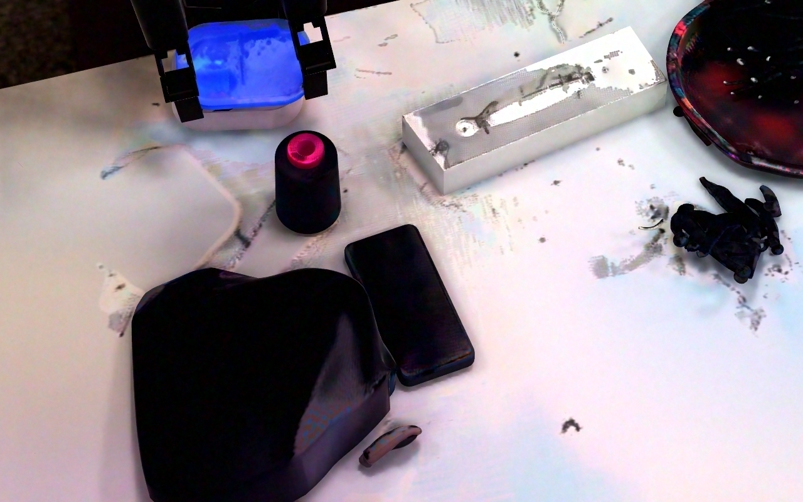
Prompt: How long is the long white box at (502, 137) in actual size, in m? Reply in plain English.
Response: Physically, the long white box at (502, 137) is about 0.26 m in length.

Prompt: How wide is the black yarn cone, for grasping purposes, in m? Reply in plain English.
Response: The black yarn cone measures 0.06 m across.

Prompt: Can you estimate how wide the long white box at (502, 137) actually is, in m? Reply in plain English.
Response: To fit around the long white box at (502, 137), the fingers should spread 0.09 m.

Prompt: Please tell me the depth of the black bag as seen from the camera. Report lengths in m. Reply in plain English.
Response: The distance from the camera to the black bag is 2.66 m.

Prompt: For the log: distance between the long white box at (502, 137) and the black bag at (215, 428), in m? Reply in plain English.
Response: Between the long white box at (502, 137) and the black bag at (215, 428), the distance is 0.43 m.

